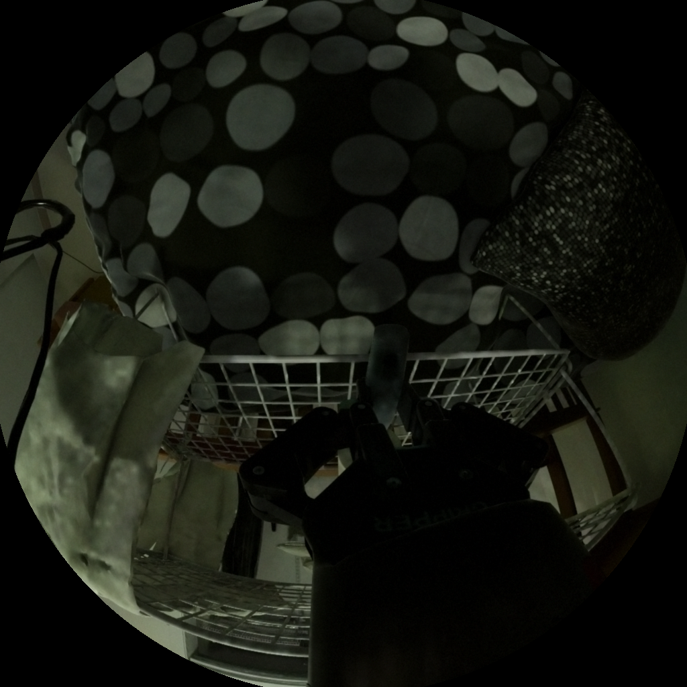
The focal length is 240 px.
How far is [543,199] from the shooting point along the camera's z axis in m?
0.164

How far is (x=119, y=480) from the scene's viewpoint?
0.263ft

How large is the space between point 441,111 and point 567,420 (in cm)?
92.9

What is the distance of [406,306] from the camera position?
1.131 ft

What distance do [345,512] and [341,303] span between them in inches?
11.19

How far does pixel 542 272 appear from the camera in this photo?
21.3 cm

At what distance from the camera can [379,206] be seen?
0.246 m

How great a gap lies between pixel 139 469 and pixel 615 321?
56.8 cm

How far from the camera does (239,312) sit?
0.314 m

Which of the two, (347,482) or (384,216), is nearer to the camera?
(347,482)

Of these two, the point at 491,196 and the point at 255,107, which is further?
the point at 491,196

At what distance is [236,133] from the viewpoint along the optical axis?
0.169 meters

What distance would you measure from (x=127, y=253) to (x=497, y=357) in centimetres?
66.6

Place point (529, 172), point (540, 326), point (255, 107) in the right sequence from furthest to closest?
point (540, 326) > point (529, 172) > point (255, 107)

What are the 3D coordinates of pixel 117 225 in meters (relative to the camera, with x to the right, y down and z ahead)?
(-0.309, -0.161, 0.199)

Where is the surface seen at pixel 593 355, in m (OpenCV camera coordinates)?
(0.551, 0.027, 0.332)

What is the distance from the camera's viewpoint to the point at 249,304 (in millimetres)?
299
